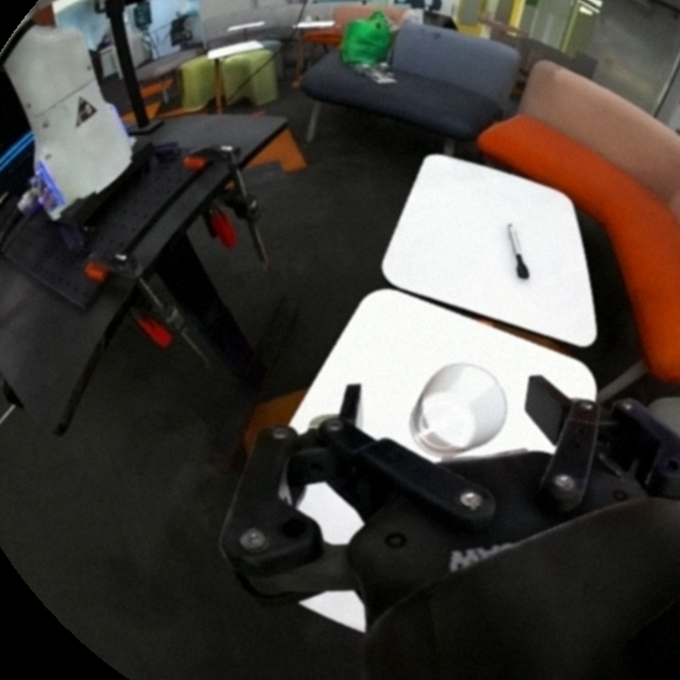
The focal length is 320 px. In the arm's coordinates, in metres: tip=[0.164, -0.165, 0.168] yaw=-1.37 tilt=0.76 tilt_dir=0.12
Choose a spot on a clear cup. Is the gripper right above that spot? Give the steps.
Clear cup: at (473, 410)
Spot straight below the gripper: (399, 442)
Error right in the picture ≈ 0.084 m
Error up in the picture ≈ 0.030 m
Picture right, in the arm's axes = (cos(yaw), sin(yaw)) = (cos(-1.37), sin(-1.37)) = (0.199, -0.980)
Picture up, in the arm's axes = (-sin(yaw), cos(yaw)) = (0.980, 0.199)
Move = error right × picture right + error up × picture up = 0.084 × (0.199, -0.980) + 0.030 × (0.980, 0.199) = (0.046, -0.076) m
New position = tip + move = (0.164, -0.165) + (0.046, -0.076) = (0.210, -0.241) m
Length of the move = √(0.046² + (-0.076)²) = 0.089 m
Lined up (within 0.02 m)? 0.089 ≥ 0.02, so no
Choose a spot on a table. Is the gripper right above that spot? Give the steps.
Table: at (445, 239)
Spot straight below the gripper: (399, 442)
Error right in the picture ≈ 0.088 m
Error up in the picture ≈ 0.311 m
Picture right, in the arm's axes = (cos(yaw), sin(yaw)) = (cos(-1.37), sin(-1.37)) = (0.199, -0.980)
Picture up, in the arm's axes = (-sin(yaw), cos(yaw)) = (0.980, 0.199)
Move = error right × picture right + error up × picture up = 0.088 × (0.199, -0.980) + 0.311 × (0.980, 0.199) = (0.322, -0.024) m
New position = tip + move = (0.164, -0.165) + (0.322, -0.024) = (0.486, -0.189) m
Length of the move = √(0.322² + (-0.024)²) = 0.323 m
Lined up (within 0.02 m)? 0.323 ≥ 0.02, so no
